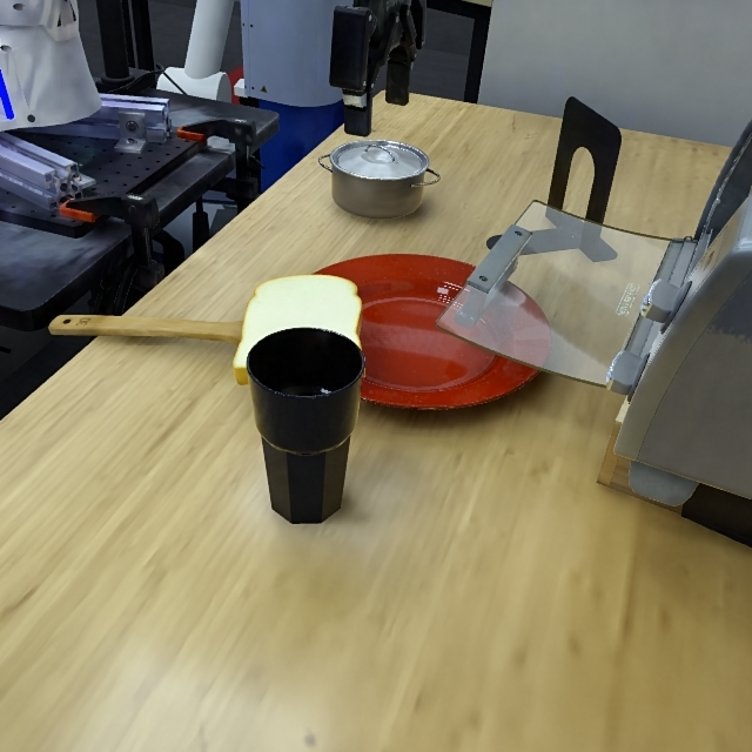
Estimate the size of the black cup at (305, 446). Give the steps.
Physical size ≈ 14.3 cm
Opposite edges: (305, 326), (305, 523)
Apparent size = 523 − 326 = 197 px
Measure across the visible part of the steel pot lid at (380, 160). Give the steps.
Physical size ≈ 12.0 cm
Opposite edges: (330, 160), (428, 160)
Apparent size = 428 − 330 = 98 px
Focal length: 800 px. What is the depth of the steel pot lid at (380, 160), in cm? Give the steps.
Depth = focal length × physical size ÷ apparent size = 800 × 12.0 ÷ 98 = 98.0 cm
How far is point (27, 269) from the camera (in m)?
0.813
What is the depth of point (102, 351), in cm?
73.6
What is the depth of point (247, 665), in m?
0.491
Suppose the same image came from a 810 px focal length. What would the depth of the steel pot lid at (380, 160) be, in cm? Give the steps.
Depth = focal length × physical size ÷ apparent size = 810 × 12.0 ÷ 98 = 99.2 cm
